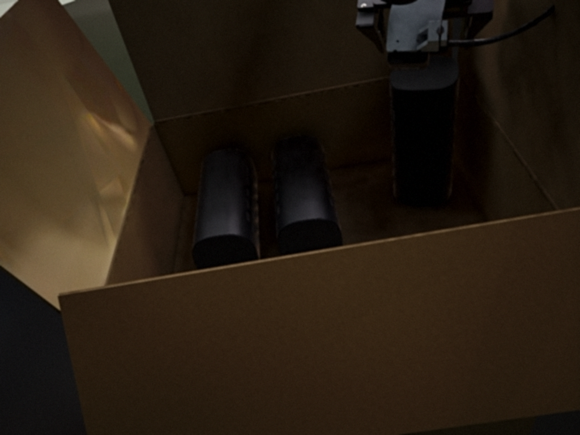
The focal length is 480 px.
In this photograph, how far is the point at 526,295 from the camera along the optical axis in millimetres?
402

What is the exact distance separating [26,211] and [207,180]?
0.312m

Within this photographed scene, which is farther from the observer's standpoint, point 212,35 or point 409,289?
point 212,35

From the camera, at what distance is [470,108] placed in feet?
2.286

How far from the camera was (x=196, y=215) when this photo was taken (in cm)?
70.3

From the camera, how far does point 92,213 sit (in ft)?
1.804

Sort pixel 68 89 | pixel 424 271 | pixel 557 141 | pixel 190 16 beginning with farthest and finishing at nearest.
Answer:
pixel 190 16 → pixel 68 89 → pixel 557 141 → pixel 424 271

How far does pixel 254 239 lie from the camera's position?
666mm

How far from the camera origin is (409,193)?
0.739 m

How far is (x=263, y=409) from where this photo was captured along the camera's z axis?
0.423 metres

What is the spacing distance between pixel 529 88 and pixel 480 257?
23.3cm

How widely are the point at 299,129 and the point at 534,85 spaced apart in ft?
1.241

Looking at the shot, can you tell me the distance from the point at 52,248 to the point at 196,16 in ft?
1.290

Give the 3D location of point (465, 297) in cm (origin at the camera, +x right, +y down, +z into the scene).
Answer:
(14.8, 6.7, 40.5)

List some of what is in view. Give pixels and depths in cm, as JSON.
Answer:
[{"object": "boxed speaker", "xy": [413, 163], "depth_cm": 69.7}]

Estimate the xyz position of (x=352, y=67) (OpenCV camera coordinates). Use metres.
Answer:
(0.095, -0.230, 0.738)

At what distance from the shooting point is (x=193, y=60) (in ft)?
2.367

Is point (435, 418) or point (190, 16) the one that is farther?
point (190, 16)
